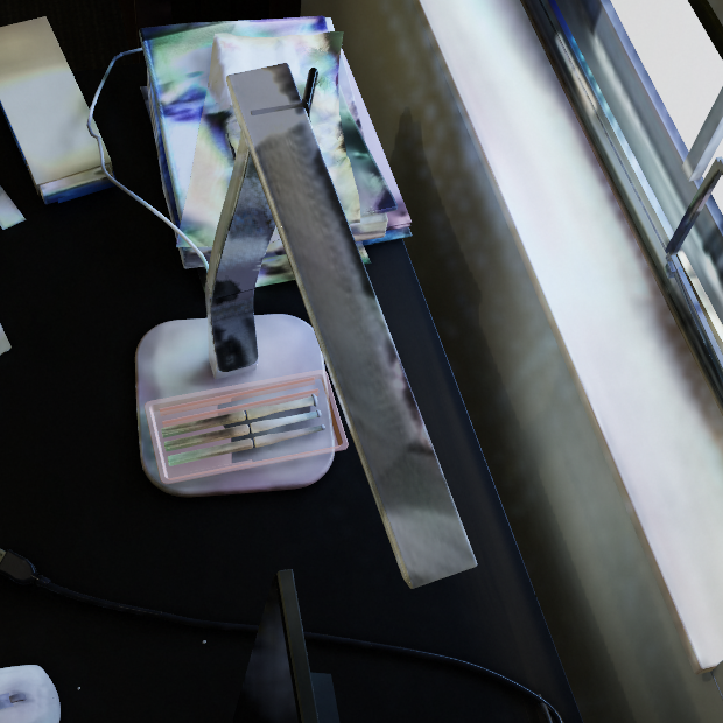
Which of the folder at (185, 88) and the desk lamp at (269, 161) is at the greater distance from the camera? The folder.
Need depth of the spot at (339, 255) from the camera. 730 mm.
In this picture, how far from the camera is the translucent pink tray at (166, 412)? 1069 mm.
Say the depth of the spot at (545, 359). 1204 mm.
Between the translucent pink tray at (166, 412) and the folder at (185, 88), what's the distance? 370 mm.
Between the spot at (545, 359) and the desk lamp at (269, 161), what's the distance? 540 mm.
